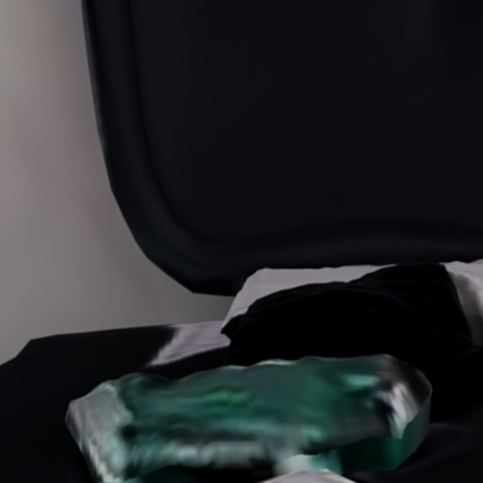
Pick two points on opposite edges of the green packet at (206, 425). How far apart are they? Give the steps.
Physical size ≈ 19.8 cm
Opposite edges: (73, 438), (430, 405)
Size in pixels = √((430 - 73)² + (438 - 405)²) = 359 px
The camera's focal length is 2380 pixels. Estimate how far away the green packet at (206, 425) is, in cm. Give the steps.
Depth = focal length · physical size / size in pixels = 2380 · 19.8 / 359 = 131.3 cm
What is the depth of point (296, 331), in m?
1.395
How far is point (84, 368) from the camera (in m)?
1.515
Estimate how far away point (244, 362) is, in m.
1.373
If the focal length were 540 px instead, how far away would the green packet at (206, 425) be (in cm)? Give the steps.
Depth = focal length · physical size / size in pixels = 540 · 19.8 / 359 = 29.8 cm
